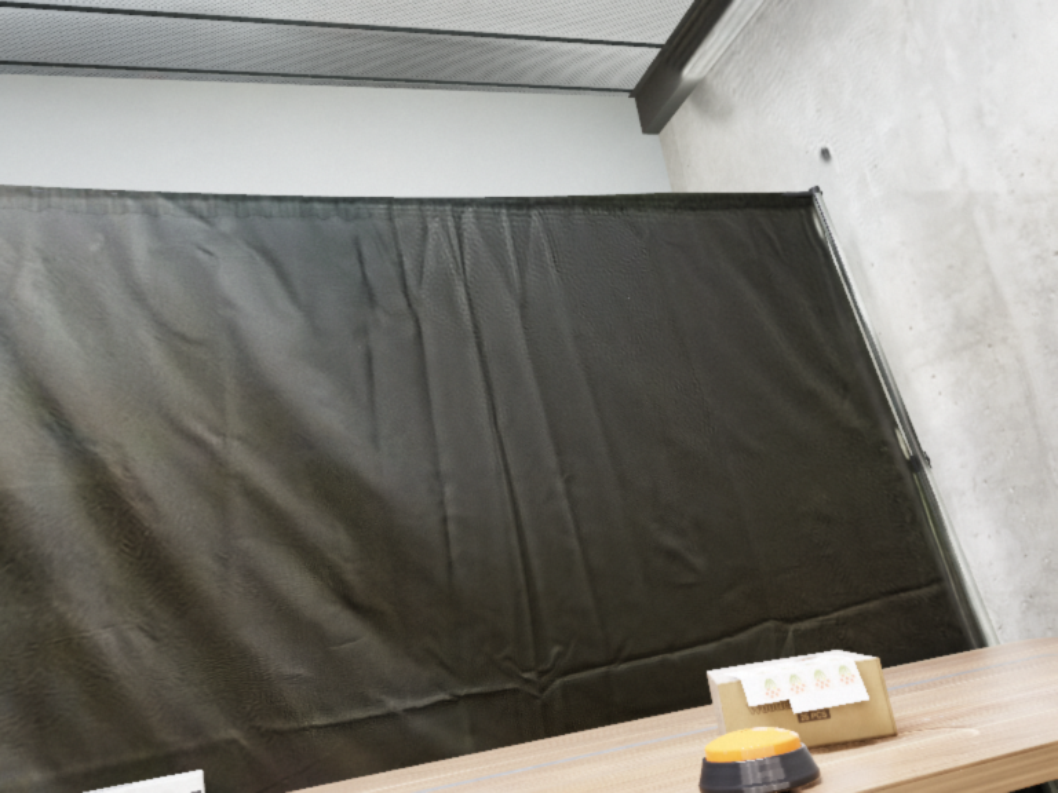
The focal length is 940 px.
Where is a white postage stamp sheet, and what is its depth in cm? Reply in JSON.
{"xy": [773, 682], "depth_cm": 81.9}
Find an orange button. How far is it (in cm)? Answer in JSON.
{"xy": [762, 760], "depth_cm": 66.8}
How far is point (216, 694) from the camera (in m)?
1.22
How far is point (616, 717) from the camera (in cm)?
137.5
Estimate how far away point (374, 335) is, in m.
1.40
